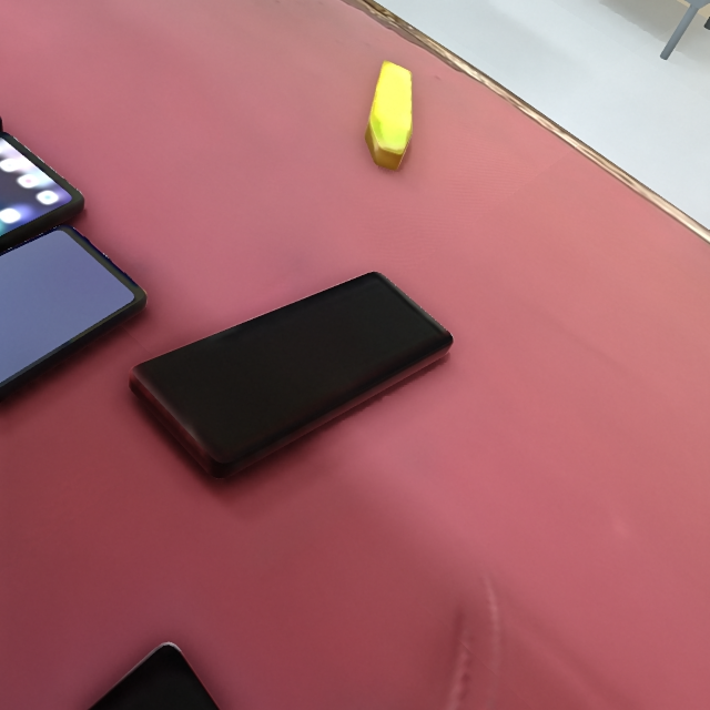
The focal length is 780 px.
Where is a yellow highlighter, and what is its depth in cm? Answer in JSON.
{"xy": [395, 91], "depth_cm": 57.7}
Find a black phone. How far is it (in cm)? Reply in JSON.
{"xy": [359, 328], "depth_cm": 42.6}
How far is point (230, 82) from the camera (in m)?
0.559
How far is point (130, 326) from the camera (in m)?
0.406
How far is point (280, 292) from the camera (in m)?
0.448
